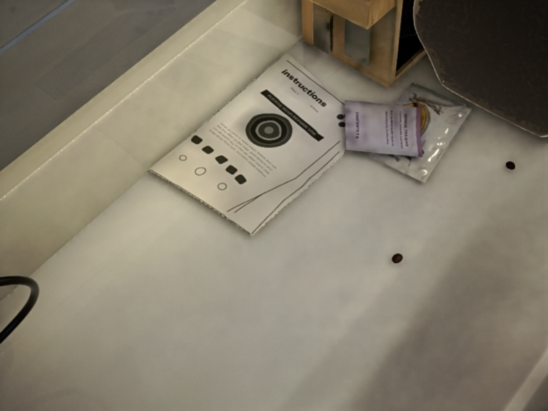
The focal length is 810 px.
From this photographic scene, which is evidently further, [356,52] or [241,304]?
[356,52]

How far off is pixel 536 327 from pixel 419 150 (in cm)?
19.7

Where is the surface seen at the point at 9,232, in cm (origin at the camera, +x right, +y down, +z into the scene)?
(-21.6, 2.2, 66.0)

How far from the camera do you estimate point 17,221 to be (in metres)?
0.661

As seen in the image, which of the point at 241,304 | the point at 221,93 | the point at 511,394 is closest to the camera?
the point at 511,394

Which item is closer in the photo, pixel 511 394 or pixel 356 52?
pixel 511 394

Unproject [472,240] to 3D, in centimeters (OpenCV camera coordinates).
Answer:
(17.5, 3.1, 70.9)

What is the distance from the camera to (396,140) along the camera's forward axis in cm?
76.5

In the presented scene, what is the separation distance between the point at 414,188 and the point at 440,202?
0.092 ft

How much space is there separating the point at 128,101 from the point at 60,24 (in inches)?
3.86

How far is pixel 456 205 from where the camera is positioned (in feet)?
2.401

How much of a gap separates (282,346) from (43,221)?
0.749 ft

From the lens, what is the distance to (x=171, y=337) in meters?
0.670

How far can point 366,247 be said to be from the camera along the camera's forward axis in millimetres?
711

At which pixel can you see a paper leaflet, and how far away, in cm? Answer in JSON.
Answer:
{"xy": [227, 155], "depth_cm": 77.2}

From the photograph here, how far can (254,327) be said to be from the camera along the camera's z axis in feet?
2.203

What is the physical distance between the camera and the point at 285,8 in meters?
0.814

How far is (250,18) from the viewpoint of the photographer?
2.537 feet
